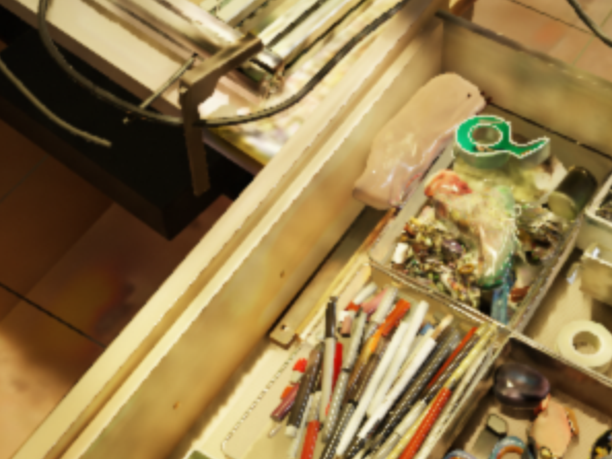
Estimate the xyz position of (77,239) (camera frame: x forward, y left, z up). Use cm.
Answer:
(207.4, 39.9, -1.8)

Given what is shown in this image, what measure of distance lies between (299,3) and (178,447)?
1.570 ft

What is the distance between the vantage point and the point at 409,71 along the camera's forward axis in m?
1.116

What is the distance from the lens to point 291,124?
118.1 cm

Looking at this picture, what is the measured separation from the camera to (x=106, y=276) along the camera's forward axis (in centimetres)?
202.4

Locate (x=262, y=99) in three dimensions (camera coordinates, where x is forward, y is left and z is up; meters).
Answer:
(1.184, 0.043, 0.131)

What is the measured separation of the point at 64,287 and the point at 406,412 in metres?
1.128

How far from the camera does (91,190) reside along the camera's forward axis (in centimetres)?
213.7

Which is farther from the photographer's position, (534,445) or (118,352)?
(534,445)

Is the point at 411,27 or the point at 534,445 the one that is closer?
the point at 534,445

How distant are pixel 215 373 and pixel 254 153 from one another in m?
0.240

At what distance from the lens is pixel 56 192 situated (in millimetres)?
2138

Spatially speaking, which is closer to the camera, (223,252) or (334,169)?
(223,252)

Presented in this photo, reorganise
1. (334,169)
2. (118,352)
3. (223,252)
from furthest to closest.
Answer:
(334,169)
(223,252)
(118,352)

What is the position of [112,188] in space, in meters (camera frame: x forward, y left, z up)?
(1.919, 0.313, 0.067)

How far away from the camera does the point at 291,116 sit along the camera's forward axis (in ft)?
3.895

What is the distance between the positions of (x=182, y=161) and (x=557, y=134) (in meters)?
0.859

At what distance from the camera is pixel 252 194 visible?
0.993 meters

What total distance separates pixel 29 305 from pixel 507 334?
1162mm

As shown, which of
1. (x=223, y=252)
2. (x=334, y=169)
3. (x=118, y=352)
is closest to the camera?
(x=118, y=352)

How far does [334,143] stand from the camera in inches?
41.34

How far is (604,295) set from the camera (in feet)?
3.544

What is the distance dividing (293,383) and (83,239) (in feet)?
3.664
